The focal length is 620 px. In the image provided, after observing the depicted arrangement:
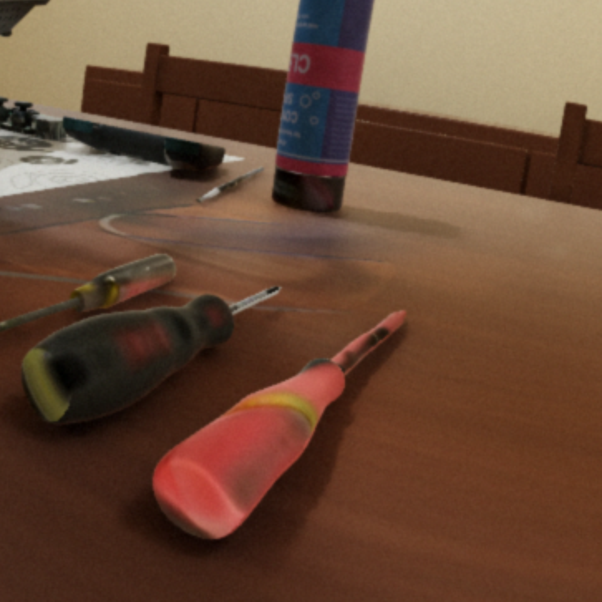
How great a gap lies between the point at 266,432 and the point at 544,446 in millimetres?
85

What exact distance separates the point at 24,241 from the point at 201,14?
2034 millimetres

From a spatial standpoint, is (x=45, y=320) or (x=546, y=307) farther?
(x=546, y=307)

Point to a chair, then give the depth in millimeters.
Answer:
(196, 83), 1051 millimeters

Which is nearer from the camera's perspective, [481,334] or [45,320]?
[45,320]

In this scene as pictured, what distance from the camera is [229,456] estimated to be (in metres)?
0.117

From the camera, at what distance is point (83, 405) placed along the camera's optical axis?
142 millimetres

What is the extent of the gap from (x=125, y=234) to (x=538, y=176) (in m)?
1.211

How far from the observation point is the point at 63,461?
0.139 metres

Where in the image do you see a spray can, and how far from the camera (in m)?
(330, 27), 0.383 m

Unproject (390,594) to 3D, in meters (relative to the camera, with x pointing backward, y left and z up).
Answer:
(-0.112, -0.015, -0.057)

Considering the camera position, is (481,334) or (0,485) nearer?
(0,485)

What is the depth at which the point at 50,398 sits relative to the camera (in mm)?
140

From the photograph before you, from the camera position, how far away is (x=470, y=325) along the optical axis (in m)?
0.255

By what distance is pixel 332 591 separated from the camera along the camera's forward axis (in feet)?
0.368

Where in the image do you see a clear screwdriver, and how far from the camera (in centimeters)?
[160, 271], 24.8 centimeters

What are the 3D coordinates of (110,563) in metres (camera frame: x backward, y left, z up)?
(-0.112, 0.038, -0.051)

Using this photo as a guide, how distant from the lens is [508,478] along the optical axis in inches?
5.94

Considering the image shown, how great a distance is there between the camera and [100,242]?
300 millimetres

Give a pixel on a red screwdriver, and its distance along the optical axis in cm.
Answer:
(234,483), 11.3 cm

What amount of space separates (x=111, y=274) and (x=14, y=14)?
39.8 centimetres
